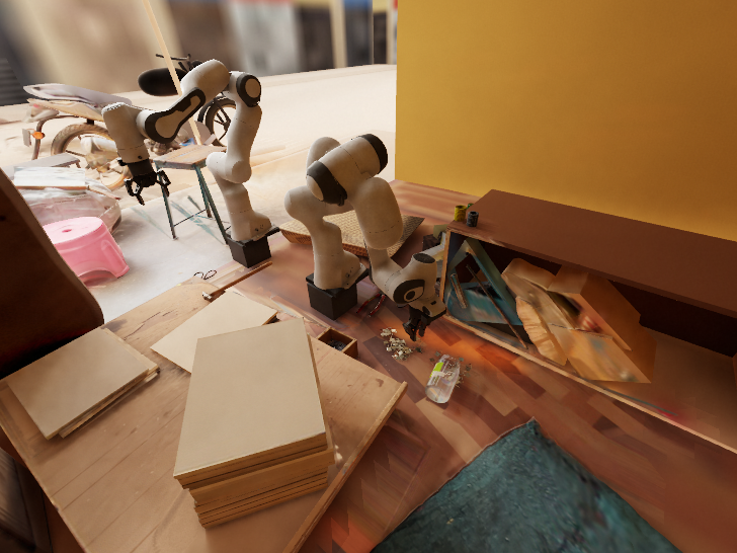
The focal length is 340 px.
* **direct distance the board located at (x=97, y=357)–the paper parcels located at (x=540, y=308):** 136.1cm
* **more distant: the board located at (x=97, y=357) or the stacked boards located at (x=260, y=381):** the board
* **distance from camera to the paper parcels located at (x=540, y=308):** 106.7cm
